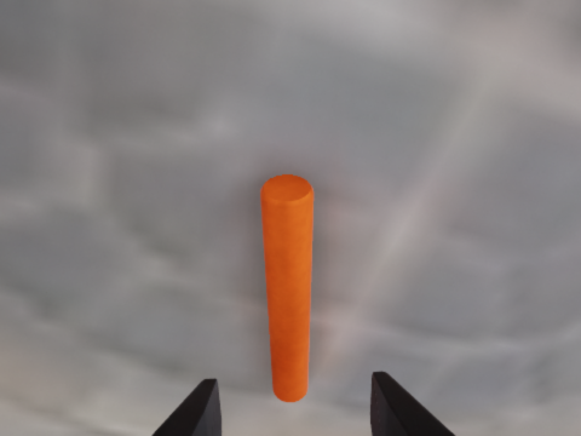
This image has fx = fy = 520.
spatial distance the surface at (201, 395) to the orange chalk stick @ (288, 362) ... 3.8 cm.
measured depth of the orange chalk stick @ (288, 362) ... 13.5 cm.
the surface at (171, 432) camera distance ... 8.5 cm.
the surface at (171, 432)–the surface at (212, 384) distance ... 2.2 cm.
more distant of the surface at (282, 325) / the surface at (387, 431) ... The surface at (282, 325).
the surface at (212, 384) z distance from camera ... 10.7 cm.
